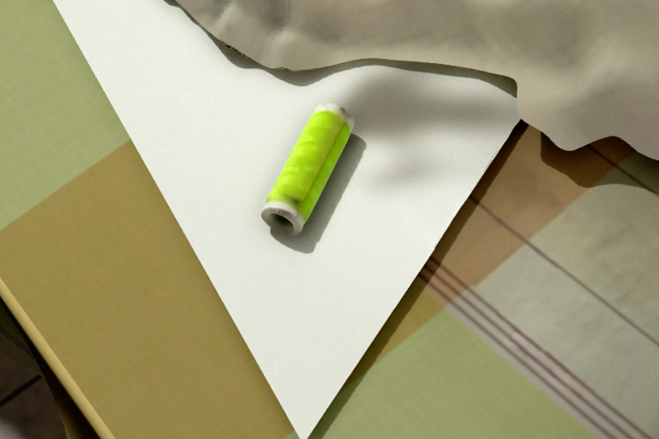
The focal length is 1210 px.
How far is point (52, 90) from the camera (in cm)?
63.4
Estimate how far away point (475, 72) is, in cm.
60.1
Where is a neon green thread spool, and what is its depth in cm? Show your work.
Location: (281, 201)
Opposite edges: (276, 230), (339, 106)
Size in the image = √((339 - 276)² + (230 - 106)²) = 139 px
Real size ≈ 6.7 cm
Distance = focal length × real size / size in the image = 1210 × 6.7 / 139 = 58.3 cm
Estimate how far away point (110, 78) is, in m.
0.63
